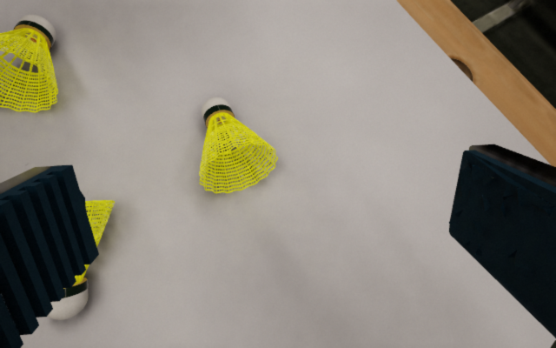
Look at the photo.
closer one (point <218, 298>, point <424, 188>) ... point <218, 298>
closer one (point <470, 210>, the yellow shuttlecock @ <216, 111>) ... point <470, 210>
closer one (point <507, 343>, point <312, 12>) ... point <507, 343>
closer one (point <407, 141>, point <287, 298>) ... point <287, 298>
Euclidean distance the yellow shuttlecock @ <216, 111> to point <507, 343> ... 32.3 cm
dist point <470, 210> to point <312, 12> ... 33.5 cm
